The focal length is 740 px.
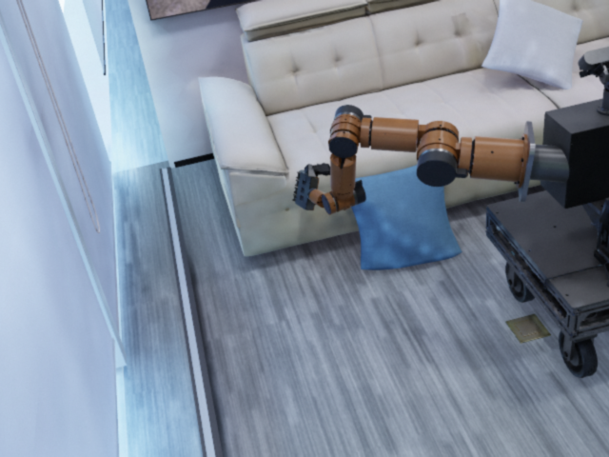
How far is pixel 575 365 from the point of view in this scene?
2.478m

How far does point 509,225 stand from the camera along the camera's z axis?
2589mm

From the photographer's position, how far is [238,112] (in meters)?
3.290

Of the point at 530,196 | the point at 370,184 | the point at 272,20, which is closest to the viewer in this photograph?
the point at 530,196

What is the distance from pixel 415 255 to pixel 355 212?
0.986ft

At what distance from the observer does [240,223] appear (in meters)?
3.112

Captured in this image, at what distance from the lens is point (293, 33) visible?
11.670 ft

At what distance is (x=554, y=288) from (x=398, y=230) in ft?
2.705

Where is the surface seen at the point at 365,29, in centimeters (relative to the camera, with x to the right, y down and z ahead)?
(29.4, -95.4, 356.2)

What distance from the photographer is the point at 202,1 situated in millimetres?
3568

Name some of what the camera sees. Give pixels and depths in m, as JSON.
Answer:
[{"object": "gray cushion", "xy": [536, 56], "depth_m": 3.312}]

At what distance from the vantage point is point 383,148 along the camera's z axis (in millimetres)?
2415

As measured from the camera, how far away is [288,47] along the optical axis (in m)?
3.517

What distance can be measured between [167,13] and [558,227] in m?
2.097

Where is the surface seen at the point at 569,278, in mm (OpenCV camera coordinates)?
(824, 155, 2328)

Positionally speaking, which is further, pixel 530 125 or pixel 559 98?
pixel 559 98

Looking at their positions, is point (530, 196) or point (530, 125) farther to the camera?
point (530, 196)

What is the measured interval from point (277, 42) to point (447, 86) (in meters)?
0.831
